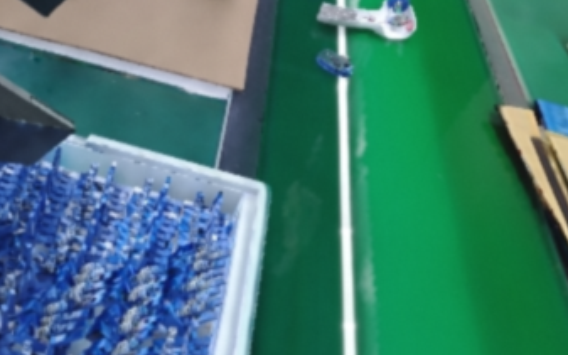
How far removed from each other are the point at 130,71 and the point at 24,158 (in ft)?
1.338

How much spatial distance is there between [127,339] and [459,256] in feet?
1.144

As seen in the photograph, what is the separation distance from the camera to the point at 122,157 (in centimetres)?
46.2

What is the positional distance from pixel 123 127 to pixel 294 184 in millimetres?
172

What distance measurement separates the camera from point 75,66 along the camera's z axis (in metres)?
0.603

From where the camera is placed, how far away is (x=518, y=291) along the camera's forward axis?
586 millimetres

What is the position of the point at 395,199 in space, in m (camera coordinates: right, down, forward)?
(0.110, 0.022, 0.626)

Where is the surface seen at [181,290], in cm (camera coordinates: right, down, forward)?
(-6.7, 7.3, 39.1)

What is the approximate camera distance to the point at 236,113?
2.055ft

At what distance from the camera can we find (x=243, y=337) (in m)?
0.372

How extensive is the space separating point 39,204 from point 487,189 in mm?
476

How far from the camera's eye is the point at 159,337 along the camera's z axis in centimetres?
39.7

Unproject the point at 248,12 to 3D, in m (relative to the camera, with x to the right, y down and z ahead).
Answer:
(-0.045, -0.207, 0.761)

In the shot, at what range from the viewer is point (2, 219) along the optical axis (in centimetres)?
38.9

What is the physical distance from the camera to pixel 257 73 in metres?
0.687

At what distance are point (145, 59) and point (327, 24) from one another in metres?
0.302

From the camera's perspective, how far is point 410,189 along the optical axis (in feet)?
2.114
